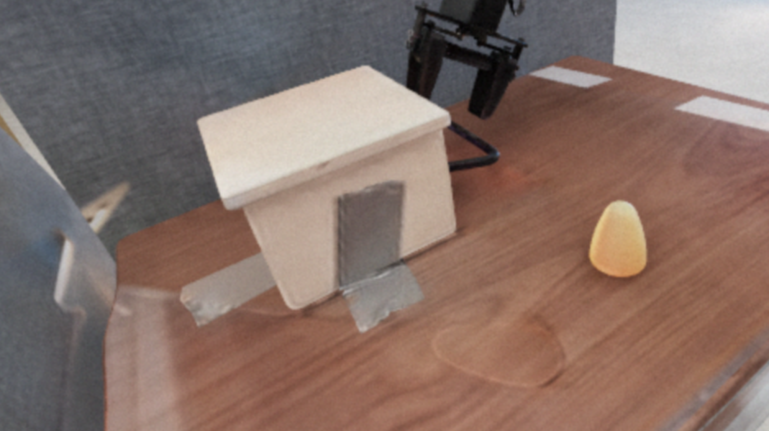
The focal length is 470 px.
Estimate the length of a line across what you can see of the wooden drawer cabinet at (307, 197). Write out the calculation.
True size ≈ 15.3 cm
Edges: (220, 194), (452, 203)
Apparent size = √((452 − 220)² + (203 − 194)²) = 232 px
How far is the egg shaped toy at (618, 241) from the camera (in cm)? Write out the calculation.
True size ≈ 4.8 cm
Edges: (618, 201), (618, 276)
Apparent size = 276 − 201 = 75 px
Depth = focal length × true size / apparent size = 470 × 4.8 / 75 = 30.1 cm
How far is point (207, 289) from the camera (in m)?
0.34
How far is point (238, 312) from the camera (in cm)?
31.2
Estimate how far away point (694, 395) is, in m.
0.22
